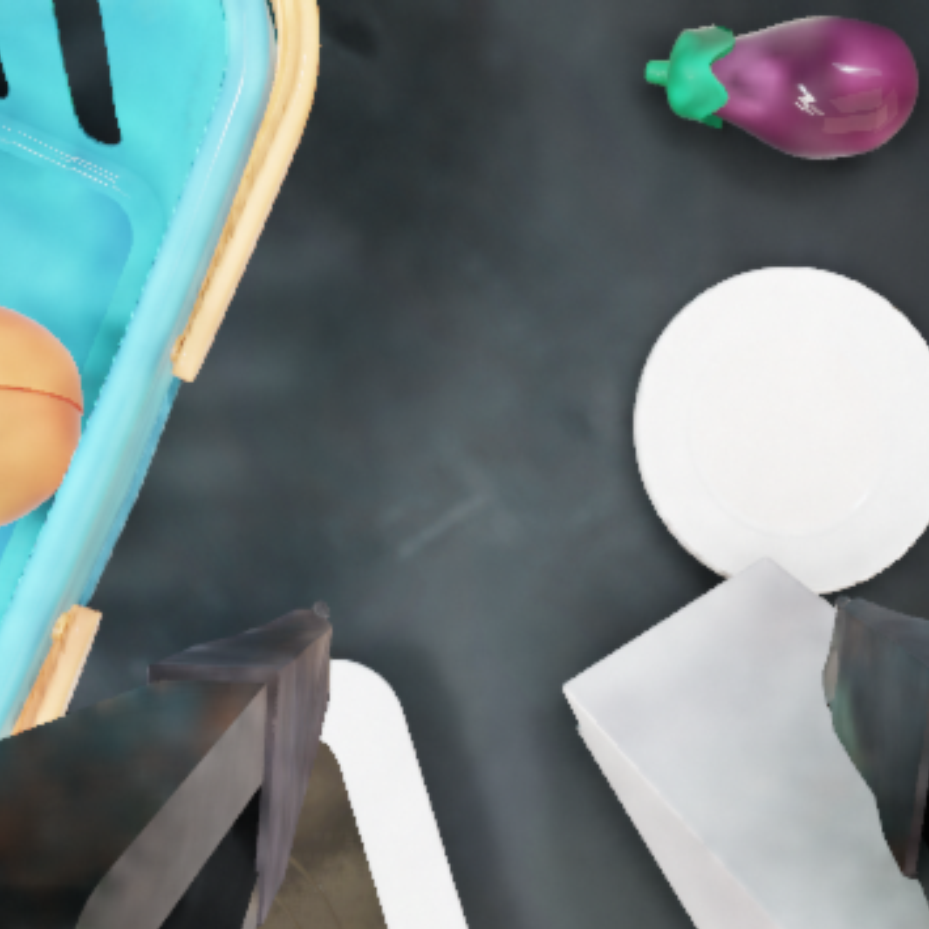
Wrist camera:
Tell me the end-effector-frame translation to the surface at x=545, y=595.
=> 0.7 cm right, 13.0 cm down, 20.2 cm forward.
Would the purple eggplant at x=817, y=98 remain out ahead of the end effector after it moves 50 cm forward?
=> Nope.
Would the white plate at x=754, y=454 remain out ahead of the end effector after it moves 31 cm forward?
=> Nope.
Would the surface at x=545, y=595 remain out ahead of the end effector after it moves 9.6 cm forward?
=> Yep.
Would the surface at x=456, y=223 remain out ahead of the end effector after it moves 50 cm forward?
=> Nope.
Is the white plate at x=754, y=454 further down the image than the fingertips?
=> Nope.
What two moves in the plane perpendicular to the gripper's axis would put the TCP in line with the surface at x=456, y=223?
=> 2.0 cm left, 3.5 cm down.
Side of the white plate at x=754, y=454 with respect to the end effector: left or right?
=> Right.
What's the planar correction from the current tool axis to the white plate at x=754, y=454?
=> 7.1 cm right, 9.7 cm down.
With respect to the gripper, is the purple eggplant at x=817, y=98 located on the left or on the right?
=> Right.
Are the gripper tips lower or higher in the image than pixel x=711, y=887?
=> Higher.
